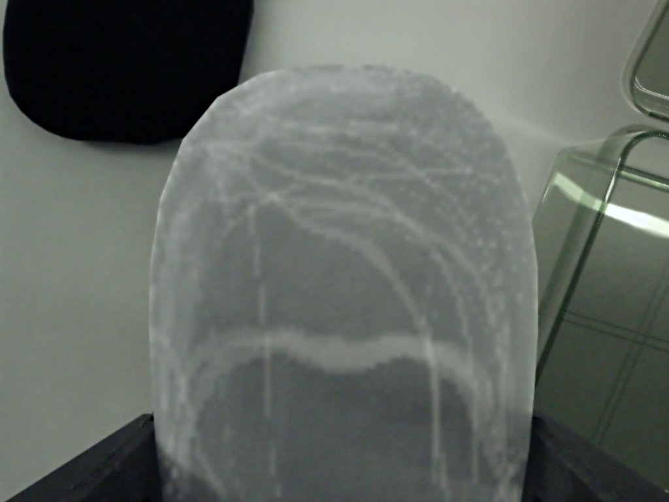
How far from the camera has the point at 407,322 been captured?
71 mm

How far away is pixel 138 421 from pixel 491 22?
0.510 feet

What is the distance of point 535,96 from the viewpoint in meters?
0.174

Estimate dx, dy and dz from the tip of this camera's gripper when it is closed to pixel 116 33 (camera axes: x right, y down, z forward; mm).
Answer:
(-64, -97, 58)

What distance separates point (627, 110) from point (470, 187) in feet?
0.444

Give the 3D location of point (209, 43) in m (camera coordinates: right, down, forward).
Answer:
(-0.036, -0.060, 0.153)

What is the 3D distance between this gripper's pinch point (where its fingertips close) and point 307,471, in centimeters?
2.0

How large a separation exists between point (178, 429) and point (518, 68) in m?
0.153

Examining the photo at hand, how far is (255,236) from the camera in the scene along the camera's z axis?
71 mm

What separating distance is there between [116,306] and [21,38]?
90mm

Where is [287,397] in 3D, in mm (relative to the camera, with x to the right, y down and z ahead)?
(-7, 20, 73)

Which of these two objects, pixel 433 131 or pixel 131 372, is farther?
pixel 131 372

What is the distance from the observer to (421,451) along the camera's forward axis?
7.4cm

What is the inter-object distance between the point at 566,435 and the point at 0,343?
7.60 inches

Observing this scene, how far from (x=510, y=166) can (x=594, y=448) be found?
4.2 centimetres

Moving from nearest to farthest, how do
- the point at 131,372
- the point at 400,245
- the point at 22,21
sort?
the point at 400,245 → the point at 22,21 → the point at 131,372

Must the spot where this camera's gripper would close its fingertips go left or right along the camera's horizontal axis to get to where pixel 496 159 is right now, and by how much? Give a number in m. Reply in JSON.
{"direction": "right", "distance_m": 0.021}

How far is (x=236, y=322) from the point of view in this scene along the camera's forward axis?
7.2 cm

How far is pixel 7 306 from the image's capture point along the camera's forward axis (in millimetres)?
190

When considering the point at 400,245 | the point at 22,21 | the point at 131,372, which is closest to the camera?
the point at 400,245

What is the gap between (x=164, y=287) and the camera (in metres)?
0.076

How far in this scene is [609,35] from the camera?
0.170 metres

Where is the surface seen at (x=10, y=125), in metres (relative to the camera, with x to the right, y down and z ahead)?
(-0.110, -0.042, 0.178)

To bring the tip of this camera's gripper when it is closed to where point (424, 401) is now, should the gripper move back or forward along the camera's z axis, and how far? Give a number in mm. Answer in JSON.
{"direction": "back", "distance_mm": 21}

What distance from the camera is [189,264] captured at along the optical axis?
73 millimetres

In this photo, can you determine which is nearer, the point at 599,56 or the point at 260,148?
the point at 260,148
